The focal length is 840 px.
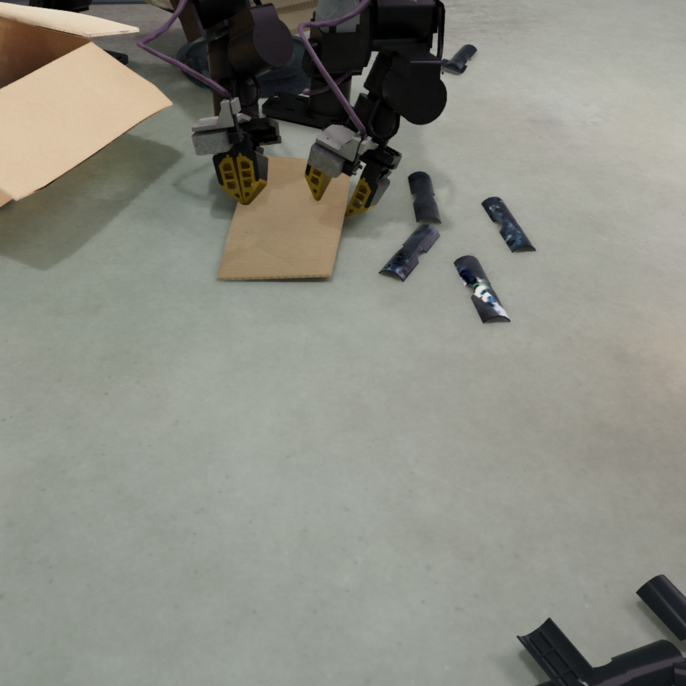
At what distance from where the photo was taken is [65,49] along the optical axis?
112.5 cm

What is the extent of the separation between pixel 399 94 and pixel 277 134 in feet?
0.634

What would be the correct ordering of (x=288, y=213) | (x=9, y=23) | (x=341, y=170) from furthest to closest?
(x=9, y=23)
(x=288, y=213)
(x=341, y=170)

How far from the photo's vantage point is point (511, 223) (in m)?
1.083

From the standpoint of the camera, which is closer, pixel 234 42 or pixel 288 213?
pixel 234 42

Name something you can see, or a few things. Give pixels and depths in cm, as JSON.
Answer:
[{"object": "open cardboard box", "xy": [91, 107], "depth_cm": 102.1}, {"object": "housing", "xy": [423, 203], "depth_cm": 110.6}, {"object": "housings", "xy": [460, 68], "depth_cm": 147.5}]

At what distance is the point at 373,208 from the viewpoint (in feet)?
3.515

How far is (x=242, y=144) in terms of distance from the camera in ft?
3.372

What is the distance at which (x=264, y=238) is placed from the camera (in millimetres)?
1018

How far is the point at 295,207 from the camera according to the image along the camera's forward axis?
3.520 ft

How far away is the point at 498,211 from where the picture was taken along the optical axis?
3.630 feet

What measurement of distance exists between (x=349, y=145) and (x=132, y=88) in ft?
1.079

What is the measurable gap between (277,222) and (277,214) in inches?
0.73

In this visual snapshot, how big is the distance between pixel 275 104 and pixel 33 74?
0.389 meters

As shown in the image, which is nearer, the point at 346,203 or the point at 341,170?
the point at 341,170

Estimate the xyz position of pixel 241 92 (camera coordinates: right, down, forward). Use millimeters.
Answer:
(-125, -308, 1033)

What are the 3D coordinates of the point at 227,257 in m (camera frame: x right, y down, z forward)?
(-0.136, -0.100, 0.985)

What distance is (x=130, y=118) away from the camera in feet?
3.414
